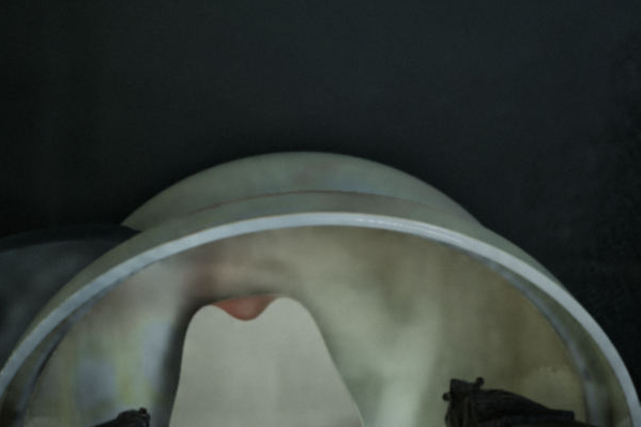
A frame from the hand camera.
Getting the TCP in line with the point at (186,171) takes 2.3 cm to the left and 4.3 cm up.
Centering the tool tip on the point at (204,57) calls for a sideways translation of 1.8 cm to the left.
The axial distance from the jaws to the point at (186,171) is 2.9 cm.
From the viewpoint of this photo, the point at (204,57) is 14.2 cm away.
